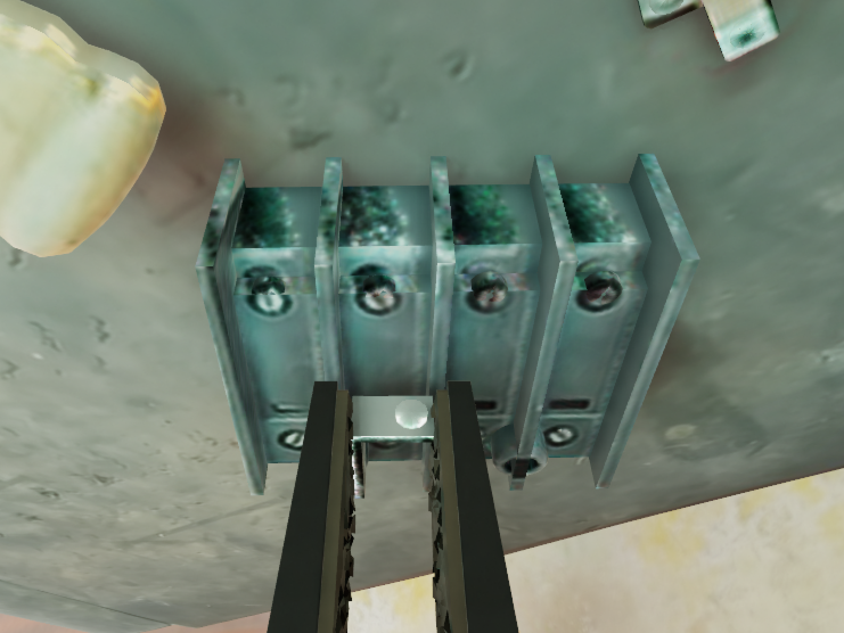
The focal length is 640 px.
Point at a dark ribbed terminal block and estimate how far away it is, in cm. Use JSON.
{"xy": [431, 284], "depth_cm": 12.2}
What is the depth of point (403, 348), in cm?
13.1
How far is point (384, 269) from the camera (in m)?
0.12
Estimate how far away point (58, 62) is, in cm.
8.9
